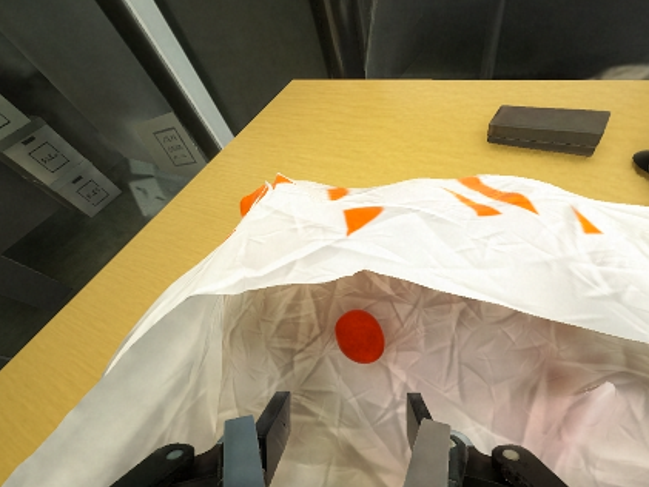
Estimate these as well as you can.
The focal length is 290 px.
### How far does the camera sit from point (x=347, y=301)? Roughly is fine.
30 cm, roughly.

### What's the depth to the dark grey block at (x=580, y=130)? Roughly is fine.
That's 32 cm.

### how far away is point (x=501, y=342) from the camera in this shot
Roughly is fine.
Roughly 23 cm.

### How far away does point (x=22, y=393) sit from the point where this was shot? Roughly is fine.
36 cm, roughly.

